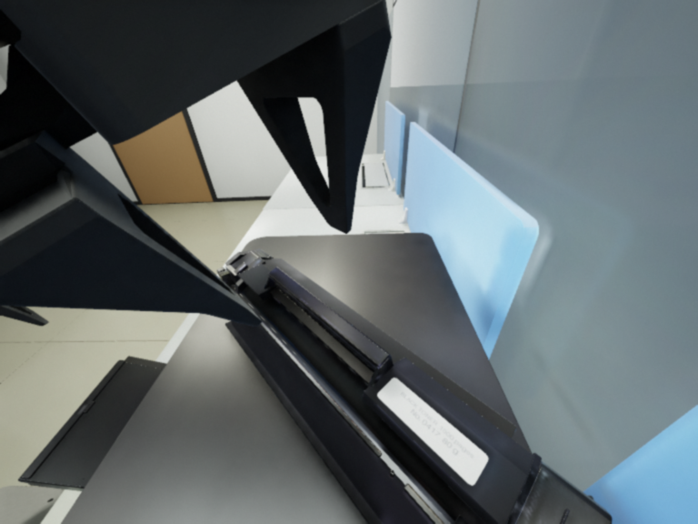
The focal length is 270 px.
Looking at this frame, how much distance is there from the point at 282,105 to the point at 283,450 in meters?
0.192

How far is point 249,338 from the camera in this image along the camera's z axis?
219 mm

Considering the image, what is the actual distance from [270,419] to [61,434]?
0.192 meters

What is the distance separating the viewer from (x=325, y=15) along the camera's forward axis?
58 millimetres

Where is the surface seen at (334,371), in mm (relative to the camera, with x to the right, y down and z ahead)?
(-9, 63, 154)

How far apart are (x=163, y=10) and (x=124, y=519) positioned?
0.226 meters

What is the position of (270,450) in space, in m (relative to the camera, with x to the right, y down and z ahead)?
(-0.049, 0.119, 0.170)

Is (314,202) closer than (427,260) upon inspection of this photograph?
Yes

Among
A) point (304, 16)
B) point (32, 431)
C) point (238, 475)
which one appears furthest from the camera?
point (32, 431)

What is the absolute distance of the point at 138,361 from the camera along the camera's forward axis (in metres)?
0.288

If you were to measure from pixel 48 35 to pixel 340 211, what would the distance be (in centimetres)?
8.9

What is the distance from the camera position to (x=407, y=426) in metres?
0.116

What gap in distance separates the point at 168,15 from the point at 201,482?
0.694 feet

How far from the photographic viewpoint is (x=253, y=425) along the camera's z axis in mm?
183

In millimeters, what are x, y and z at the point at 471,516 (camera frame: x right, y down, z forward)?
(46, 96, 102)

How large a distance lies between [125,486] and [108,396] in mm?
138

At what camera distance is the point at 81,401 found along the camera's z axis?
127.1cm

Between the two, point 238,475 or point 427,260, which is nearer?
point 238,475

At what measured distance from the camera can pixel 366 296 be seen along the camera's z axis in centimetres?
28.6

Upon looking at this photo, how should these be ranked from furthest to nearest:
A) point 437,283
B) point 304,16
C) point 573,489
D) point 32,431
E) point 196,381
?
point 32,431
point 437,283
point 196,381
point 573,489
point 304,16

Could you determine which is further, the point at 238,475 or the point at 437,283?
the point at 437,283

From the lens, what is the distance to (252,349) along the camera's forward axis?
0.220m

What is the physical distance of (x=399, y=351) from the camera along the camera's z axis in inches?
6.22
